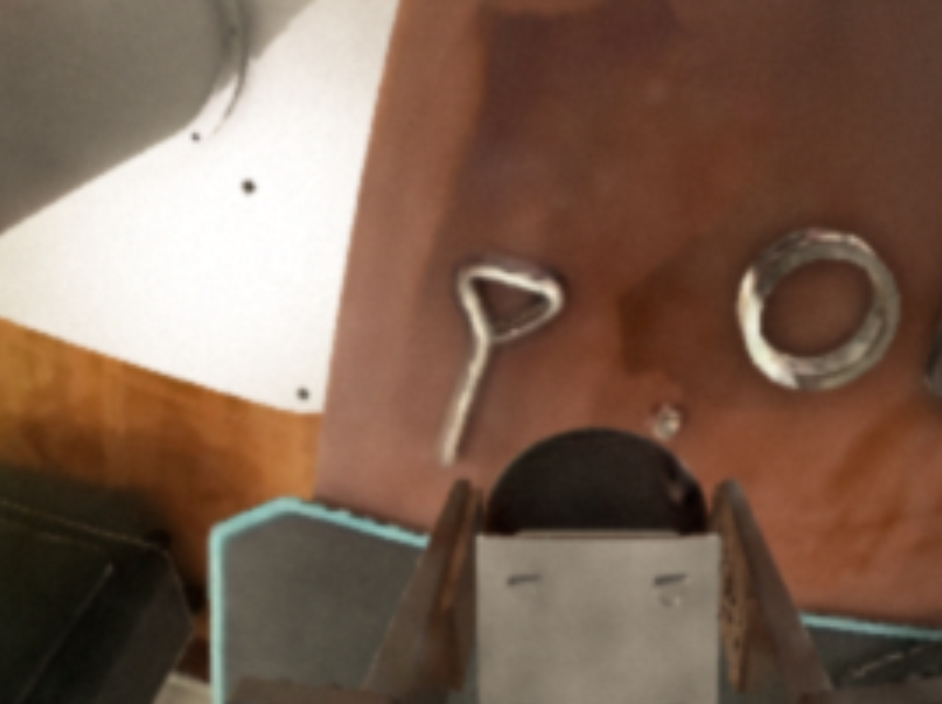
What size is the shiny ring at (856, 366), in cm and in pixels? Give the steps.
True size ≈ 4.4 cm
Edge pixels: (746, 344), (889, 273)
Size in the image = √((889 - 746)² + (344 - 273)²) = 160 px
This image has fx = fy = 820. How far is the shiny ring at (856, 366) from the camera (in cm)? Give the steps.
Depth = focal length × true size / size in the image = 820 × 4.4 / 160 = 22.6 cm
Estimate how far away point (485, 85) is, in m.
0.21
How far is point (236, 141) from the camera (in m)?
0.57
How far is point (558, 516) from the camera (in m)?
0.18
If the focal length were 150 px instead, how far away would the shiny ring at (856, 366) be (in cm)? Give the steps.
Depth = focal length × true size / size in the image = 150 × 4.4 / 160 = 4.1 cm
